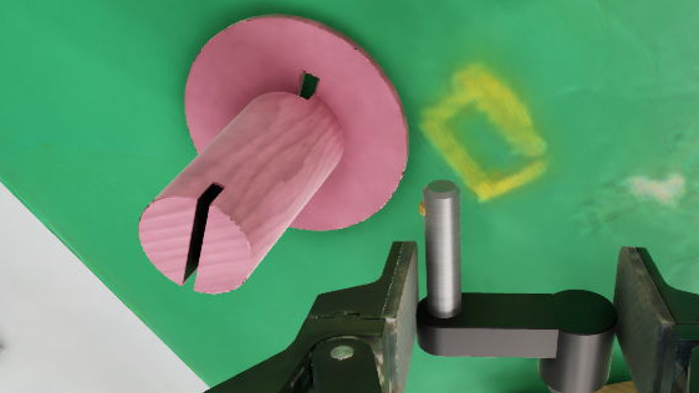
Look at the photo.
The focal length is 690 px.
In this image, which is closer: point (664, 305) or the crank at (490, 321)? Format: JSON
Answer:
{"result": "point (664, 305)"}
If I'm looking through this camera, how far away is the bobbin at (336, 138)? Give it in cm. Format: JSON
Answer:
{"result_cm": 21.4}
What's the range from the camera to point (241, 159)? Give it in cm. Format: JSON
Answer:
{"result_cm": 17.9}
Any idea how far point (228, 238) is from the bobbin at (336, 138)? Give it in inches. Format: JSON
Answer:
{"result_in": 2.3}
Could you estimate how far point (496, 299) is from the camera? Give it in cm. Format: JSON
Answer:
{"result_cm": 16.1}
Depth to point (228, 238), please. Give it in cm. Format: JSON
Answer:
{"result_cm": 16.6}
